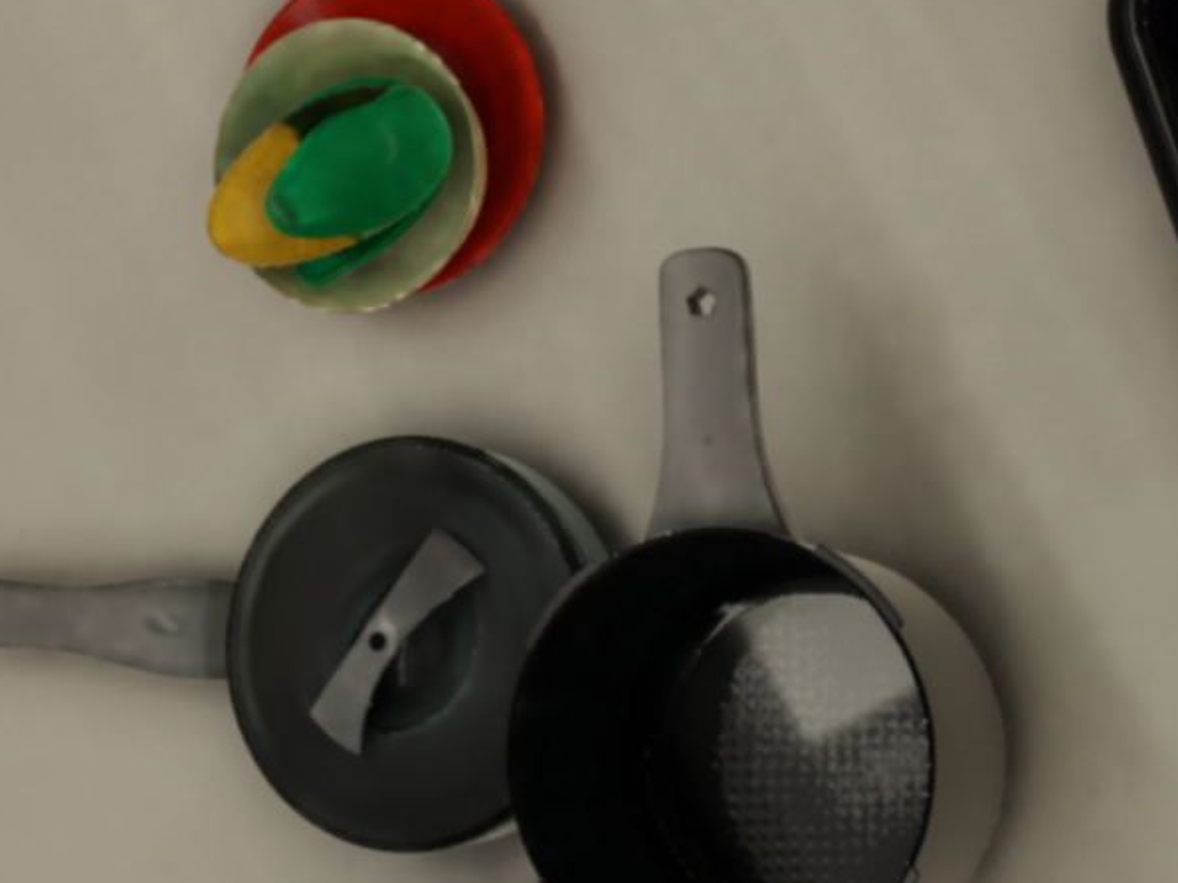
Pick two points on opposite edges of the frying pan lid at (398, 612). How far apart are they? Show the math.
Real span ≈ 11.3 cm
Opposite edges: (336, 837), (446, 439)
Span in the image = sqrt((446 - 336)^2 + (837 - 439)^2) = 413 px
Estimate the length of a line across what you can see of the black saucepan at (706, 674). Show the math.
Real span ≈ 11.3 cm
Opposite edges: (509, 791), (887, 568)
Span in the image = sqrt((887 - 509)^2 + (791 - 568)^2) = 439 px
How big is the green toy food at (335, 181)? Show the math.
Real span ≈ 7.0 cm
Opposite edges: (235, 259), (435, 104)
Span in the image = sqrt((435 - 235)^2 + (259 - 104)^2) = 253 px
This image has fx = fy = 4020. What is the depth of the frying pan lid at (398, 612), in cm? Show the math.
Depth = focal length * real span / span in the image = 4020 * 11.3 / 413 = 110.0 cm
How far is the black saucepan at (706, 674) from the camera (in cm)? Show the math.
Depth = focal length * real span / span in the image = 4020 * 11.3 / 439 = 103.5 cm
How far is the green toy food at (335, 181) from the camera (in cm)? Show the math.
Depth = focal length * real span / span in the image = 4020 * 7.0 / 253 = 111.2 cm
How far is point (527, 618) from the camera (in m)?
1.085
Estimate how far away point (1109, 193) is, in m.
1.066
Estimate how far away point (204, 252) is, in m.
1.179
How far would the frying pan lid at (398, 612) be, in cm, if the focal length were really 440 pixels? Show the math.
Depth = focal length * real span / span in the image = 440 * 11.3 / 413 = 12.0 cm
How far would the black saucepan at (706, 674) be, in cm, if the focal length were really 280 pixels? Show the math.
Depth = focal length * real span / span in the image = 280 * 11.3 / 439 = 7.2 cm
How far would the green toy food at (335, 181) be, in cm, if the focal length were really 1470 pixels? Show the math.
Depth = focal length * real span / span in the image = 1470 * 7.0 / 253 = 40.7 cm
